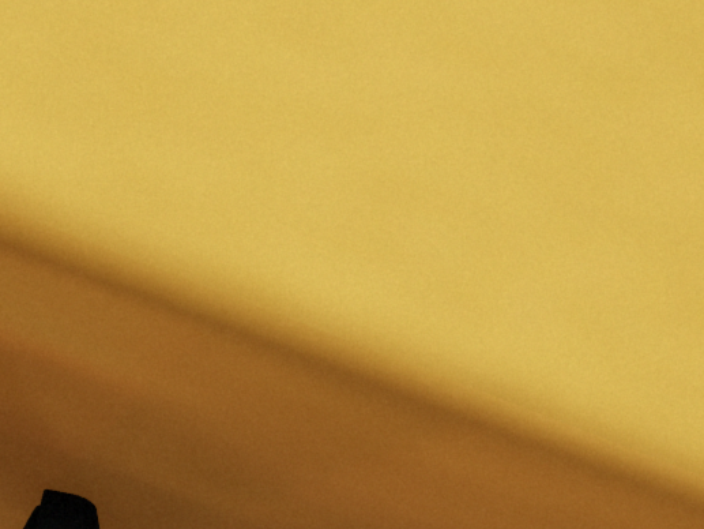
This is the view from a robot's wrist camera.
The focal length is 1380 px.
<question>Guess how far pixel (270, 168) is from the lens.</question>
<answer>80 mm</answer>
<question>From where this photo was taken, how far away is pixel (149, 454)?</question>
<answer>95 mm</answer>
<question>Using depth, how far is pixel (565, 469) from pixel (327, 192)?</question>
<answer>21 mm</answer>
<question>Along the viewing direction, how far away is pixel (296, 499)?</question>
<answer>95 mm</answer>
<question>Give an estimate of the distance between pixel (602, 258) and pixel (41, 203).</question>
<answer>33 mm</answer>
<question>From pixel (270, 168), how far is pixel (149, 454)?</question>
<answer>26 mm</answer>
<question>Need depth of pixel (327, 192) from the camera.</question>
<answer>80 mm</answer>
<question>Estimate the camera's range to pixel (602, 258).</question>
<answer>84 mm</answer>
